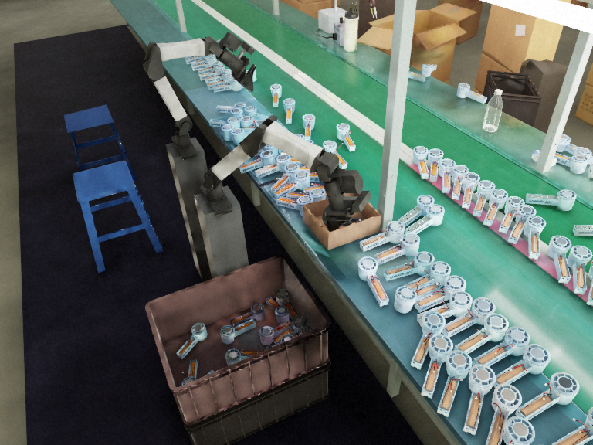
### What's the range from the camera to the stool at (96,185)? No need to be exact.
2.5 m

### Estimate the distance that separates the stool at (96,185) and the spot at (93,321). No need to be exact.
0.7 m

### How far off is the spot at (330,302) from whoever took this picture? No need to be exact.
2.4 m

